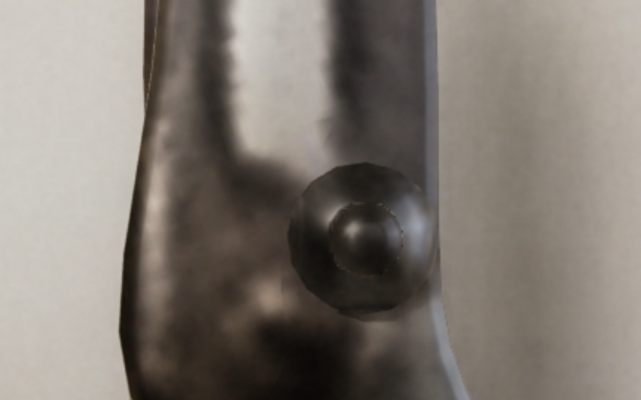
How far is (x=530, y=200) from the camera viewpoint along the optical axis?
14.1 centimetres

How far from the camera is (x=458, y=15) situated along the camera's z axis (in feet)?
0.460

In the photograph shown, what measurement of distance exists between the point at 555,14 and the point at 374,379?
7.1 centimetres

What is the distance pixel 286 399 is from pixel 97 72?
6.7cm

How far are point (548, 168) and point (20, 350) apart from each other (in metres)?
0.070

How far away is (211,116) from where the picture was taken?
0.086 metres

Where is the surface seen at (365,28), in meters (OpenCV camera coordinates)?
(0.003, -0.013, 0.087)

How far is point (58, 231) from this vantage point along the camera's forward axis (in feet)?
0.457

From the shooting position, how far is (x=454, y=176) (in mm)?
141

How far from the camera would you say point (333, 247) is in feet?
0.269

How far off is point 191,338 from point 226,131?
16mm

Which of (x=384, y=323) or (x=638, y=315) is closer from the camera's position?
(x=384, y=323)

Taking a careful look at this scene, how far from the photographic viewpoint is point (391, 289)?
85 mm

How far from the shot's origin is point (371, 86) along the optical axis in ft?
0.284

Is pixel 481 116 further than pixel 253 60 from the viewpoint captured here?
Yes

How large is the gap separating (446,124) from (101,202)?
4.5cm

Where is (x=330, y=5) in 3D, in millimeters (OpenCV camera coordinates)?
(1, -15, 86)

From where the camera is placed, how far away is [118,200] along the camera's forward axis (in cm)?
13.9

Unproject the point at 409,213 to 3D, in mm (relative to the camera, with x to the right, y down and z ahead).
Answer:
(7, 1, 85)

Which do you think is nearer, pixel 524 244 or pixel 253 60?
pixel 253 60
